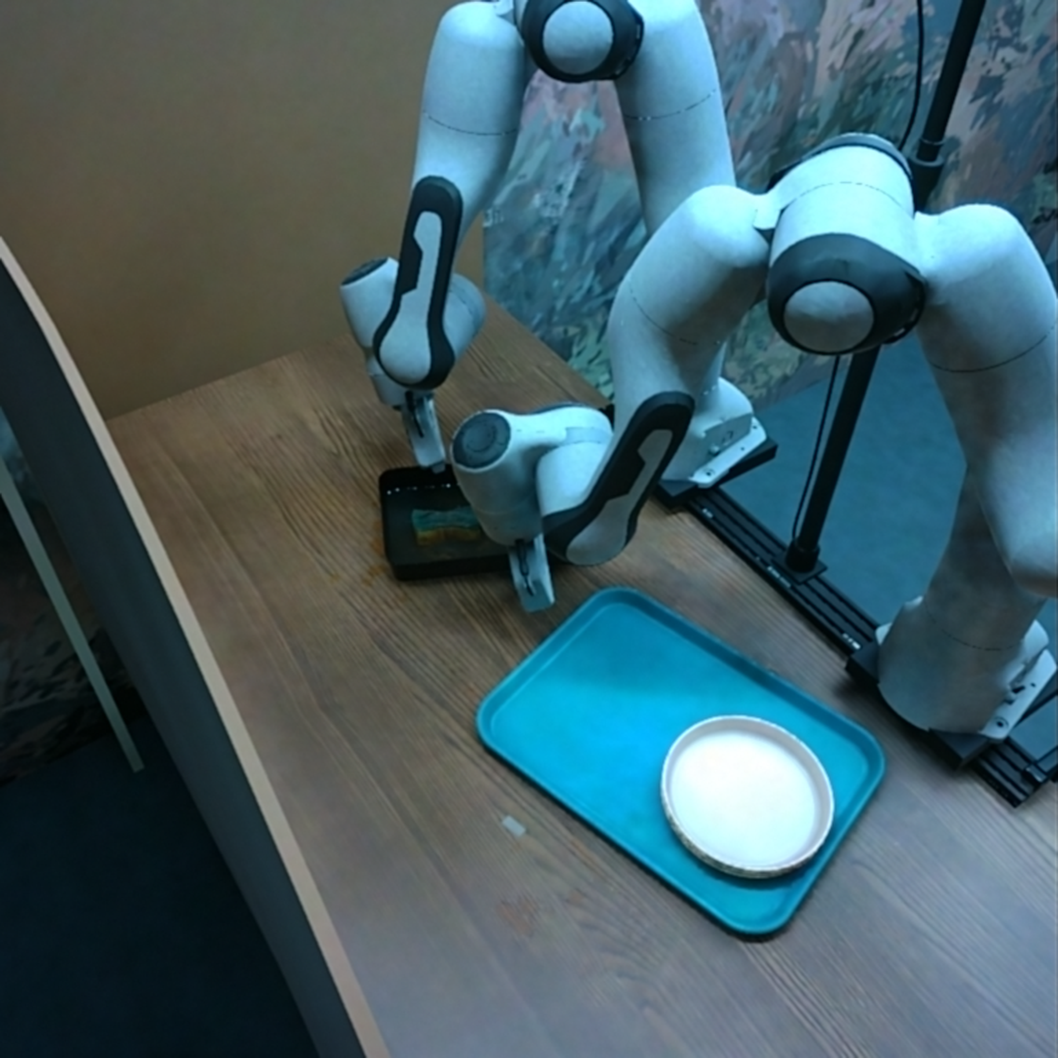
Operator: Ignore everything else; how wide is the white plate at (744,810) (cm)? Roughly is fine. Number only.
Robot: 18
